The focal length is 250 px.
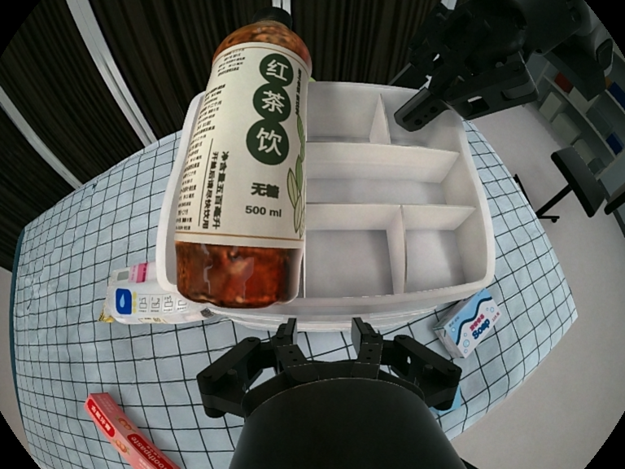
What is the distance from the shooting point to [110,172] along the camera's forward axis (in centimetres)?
45.0

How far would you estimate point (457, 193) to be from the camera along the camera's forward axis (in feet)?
0.541

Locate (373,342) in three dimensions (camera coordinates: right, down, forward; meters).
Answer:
(0.039, 0.068, 0.143)

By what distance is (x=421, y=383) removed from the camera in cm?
10.3

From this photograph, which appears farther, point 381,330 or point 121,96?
point 121,96

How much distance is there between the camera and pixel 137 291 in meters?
0.284

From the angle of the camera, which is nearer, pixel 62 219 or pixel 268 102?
pixel 268 102

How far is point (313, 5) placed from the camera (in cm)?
47.2

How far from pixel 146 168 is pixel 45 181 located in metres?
0.700

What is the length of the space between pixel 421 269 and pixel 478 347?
274 millimetres

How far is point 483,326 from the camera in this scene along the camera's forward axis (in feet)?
0.908

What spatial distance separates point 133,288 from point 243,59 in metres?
0.335

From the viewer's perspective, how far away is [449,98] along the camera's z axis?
120mm

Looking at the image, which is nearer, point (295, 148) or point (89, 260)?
point (295, 148)

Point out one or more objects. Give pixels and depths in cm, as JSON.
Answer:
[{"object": "red toothpaste box", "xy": [130, 440], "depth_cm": 19.8}, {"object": "tea bottle", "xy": [220, 241], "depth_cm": 9.3}]

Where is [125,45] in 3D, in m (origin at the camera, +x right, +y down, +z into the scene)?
(-0.476, -0.482, 0.367)

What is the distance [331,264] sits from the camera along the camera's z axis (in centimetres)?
16.1
